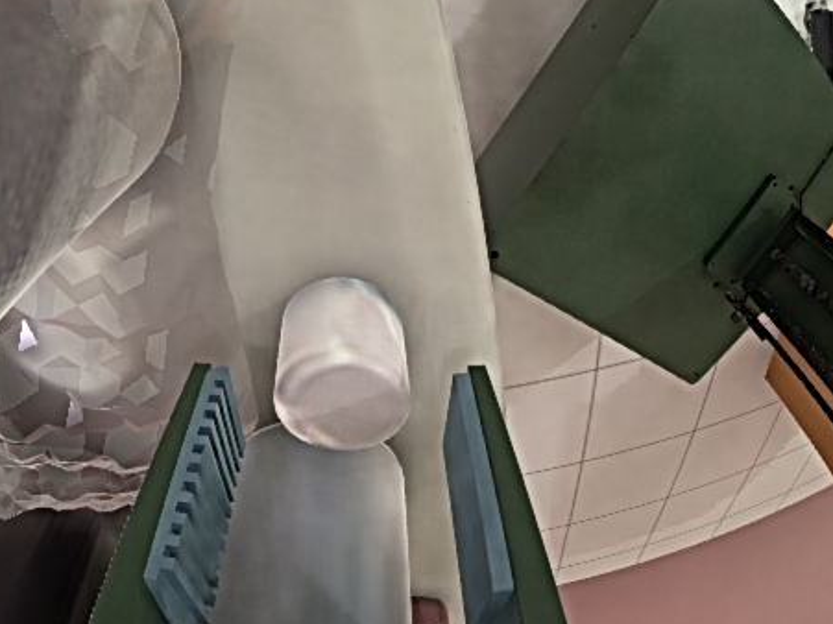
end effector advance needed to reach the spot at column 298, row 331 (meters) ... 0.015
left/right shift for the spot at column 298, row 331 (meters; positive means left) ... 0.009
in-hand camera vertical offset from the gripper axis to the spot at column 298, row 331 (meters; use signs: + is up) ... 0.010
